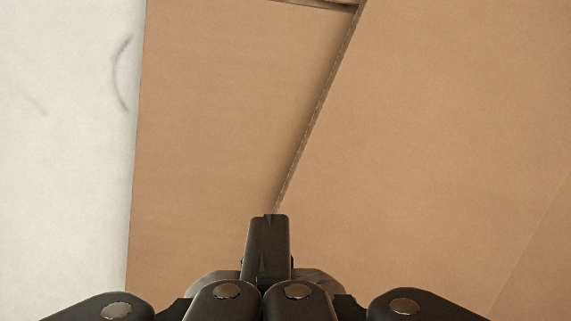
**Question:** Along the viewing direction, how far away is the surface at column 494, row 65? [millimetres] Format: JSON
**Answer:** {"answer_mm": 205}

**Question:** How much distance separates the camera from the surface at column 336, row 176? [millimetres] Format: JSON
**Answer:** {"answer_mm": 217}

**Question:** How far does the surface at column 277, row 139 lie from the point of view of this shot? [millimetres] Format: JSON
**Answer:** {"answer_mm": 221}

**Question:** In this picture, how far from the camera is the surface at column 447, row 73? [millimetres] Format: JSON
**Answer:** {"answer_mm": 206}

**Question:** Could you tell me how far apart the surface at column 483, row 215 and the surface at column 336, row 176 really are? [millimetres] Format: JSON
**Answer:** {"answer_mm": 68}

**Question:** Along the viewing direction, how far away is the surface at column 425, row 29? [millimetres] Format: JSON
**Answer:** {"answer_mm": 201}

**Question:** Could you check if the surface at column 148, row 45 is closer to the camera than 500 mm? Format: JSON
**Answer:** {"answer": true}

